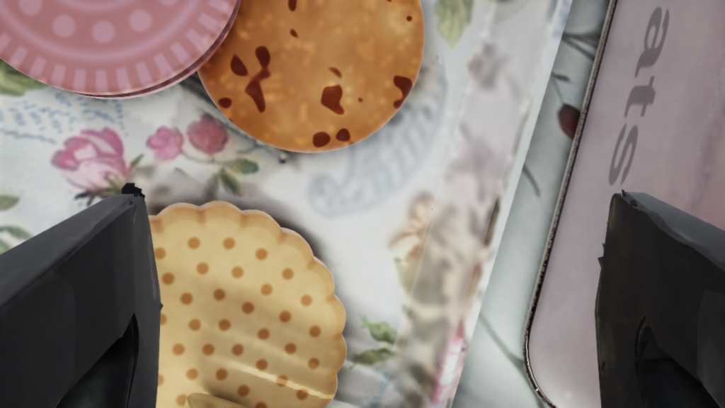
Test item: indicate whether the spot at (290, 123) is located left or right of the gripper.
left
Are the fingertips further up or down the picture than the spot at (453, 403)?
up
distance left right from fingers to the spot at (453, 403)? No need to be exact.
0.02 m to the right
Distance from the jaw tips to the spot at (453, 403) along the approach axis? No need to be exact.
approximately 0.05 m
